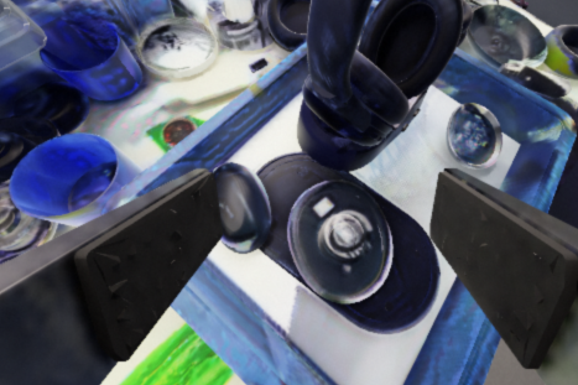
> 200 millimeters of clearance, enough for the black oval speaker housing near <342, 220>? Return a boolean.
true
> Is the blue cup near <119, 81> nearer to the camera than the black oval speaker housing near <342, 220>, or the other way round?
the black oval speaker housing
> Along the viewing direction, how far away is the black headphones near <400, 71> in millimetres?
225 millimeters
